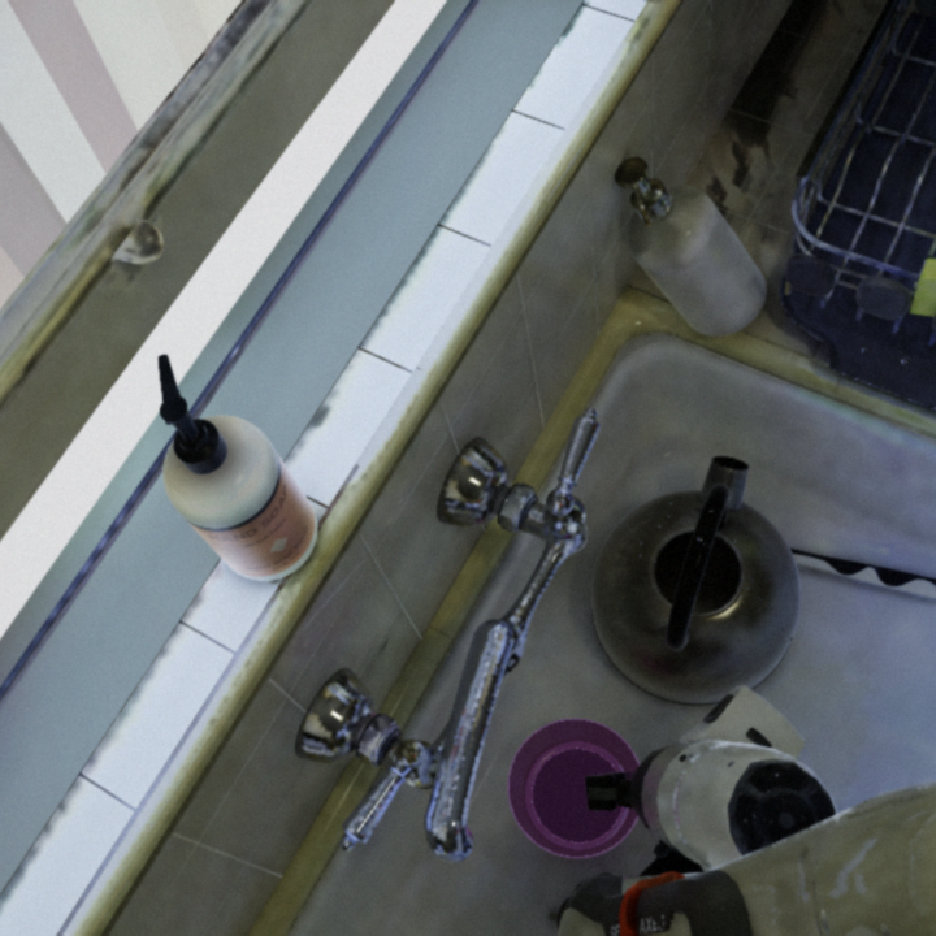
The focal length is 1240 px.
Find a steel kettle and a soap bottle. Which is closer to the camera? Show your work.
Steel kettle: at (703, 566), depth ~ 96.6 cm
Soap bottle: at (258, 502), depth ~ 69.3 cm
Comparison: 69.3 < 96.6
Closer to the camera: soap bottle
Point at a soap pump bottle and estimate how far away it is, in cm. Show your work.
Pixel: (675, 246)
Opposite edges: (660, 290), (735, 234)
Size in pixels = sqrt((735 - 660)**2 + (290 - 234)**2) = 94 px
True size ~ 7.6 cm
Depth = focal length * true size / size in pixels = 1240 * 7.6 / 94 = 100.3 cm
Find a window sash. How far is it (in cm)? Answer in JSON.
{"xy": [102, 285], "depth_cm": 57.4}
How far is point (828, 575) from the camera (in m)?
1.175
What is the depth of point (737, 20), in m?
1.102
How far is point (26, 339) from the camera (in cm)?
55.8
